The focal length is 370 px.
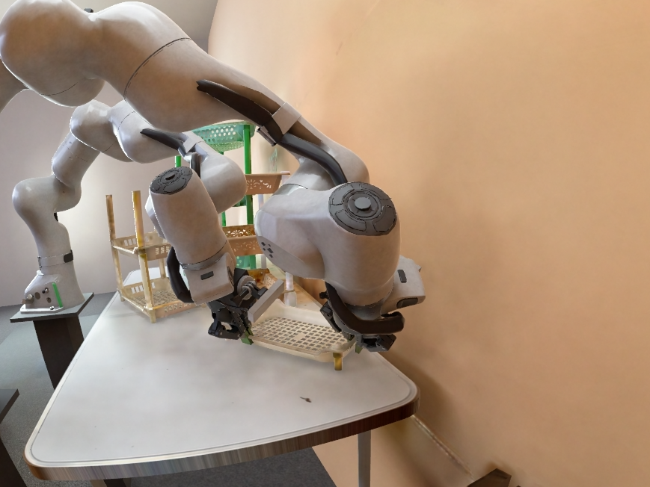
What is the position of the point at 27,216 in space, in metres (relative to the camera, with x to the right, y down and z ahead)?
(-0.814, -0.078, 0.772)

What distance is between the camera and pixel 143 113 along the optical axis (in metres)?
0.367

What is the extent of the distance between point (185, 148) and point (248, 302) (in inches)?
12.53

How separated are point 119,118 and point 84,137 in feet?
0.385

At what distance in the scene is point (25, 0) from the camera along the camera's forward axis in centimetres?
23.2

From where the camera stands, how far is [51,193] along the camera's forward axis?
828 mm

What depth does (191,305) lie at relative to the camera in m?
0.911

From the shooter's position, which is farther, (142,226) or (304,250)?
(142,226)

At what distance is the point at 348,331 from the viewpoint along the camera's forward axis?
20.18 inches

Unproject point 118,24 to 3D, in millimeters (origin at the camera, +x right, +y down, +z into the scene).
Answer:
(-232, -246, 315)

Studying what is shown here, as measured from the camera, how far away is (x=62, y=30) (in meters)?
0.267

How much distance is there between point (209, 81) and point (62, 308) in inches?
34.81

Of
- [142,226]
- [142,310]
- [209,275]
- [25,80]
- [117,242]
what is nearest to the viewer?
[25,80]

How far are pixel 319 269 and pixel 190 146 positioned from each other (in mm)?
409

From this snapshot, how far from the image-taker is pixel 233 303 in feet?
1.765

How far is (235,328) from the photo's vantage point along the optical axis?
657 mm

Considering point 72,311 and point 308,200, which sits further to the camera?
point 72,311
